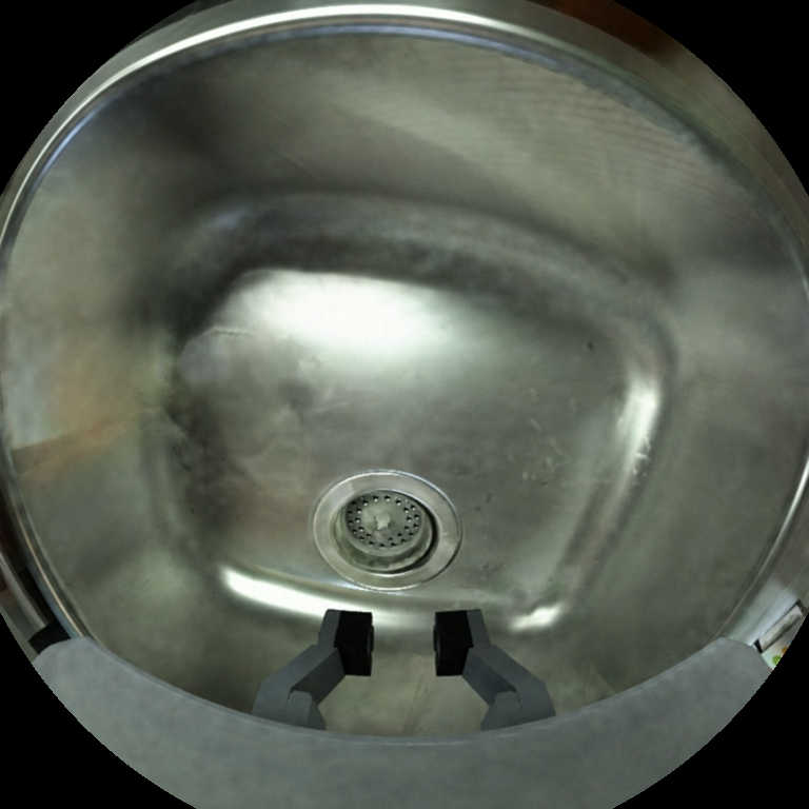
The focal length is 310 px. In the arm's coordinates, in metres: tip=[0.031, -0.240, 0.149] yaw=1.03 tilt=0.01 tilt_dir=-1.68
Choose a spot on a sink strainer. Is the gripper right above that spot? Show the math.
Sink strainer: pixel (394, 544)
Where the gripper would land: (405, 469)
Error right in the picture: about -0.009 m
Error up in the picture: about -0.087 m
Picture right, in the arm's axes = (cos(yaw), sin(yaw)) = (cos(1.03), sin(1.03)) = (0.515, 0.857)
Picture up, in the arm's axes = (-sin(yaw), cos(yaw)) = (-0.857, 0.515)
Move = error right * picture right + error up * picture up = -0.009 * (0.515, 0.857) + (-0.087) * (-0.857, 0.515) = (0.070, -0.053) m
New position = tip + move = (0.031, -0.240) + (0.070, -0.053) = (0.101, -0.293) m
Distance to move = sqrt(0.070^2 + (-0.053)^2) = 0.088 m
Lined up (within 0.02 m)? 0.088 >= 0.02, so no
